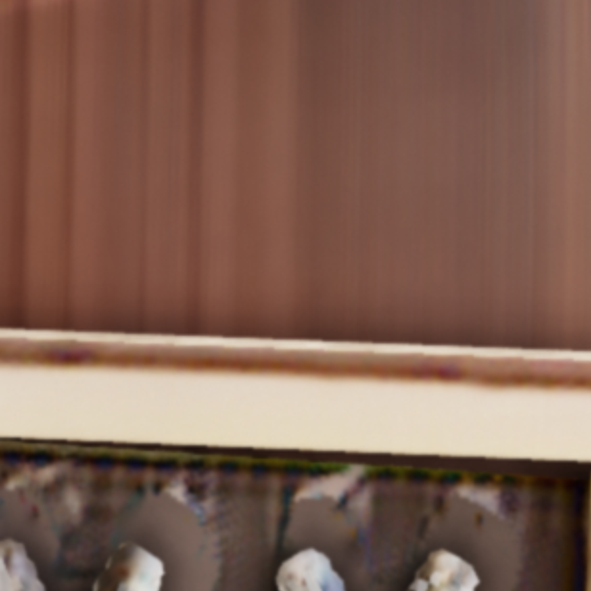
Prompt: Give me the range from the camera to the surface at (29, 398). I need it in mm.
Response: About 231mm

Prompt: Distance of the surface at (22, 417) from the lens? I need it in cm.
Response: About 23.2cm

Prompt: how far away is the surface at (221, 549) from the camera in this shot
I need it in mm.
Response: About 250mm

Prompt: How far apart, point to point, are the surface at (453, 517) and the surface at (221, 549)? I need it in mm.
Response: About 47mm

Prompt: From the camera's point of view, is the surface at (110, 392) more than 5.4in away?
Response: Yes

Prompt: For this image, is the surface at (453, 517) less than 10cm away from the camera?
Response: No

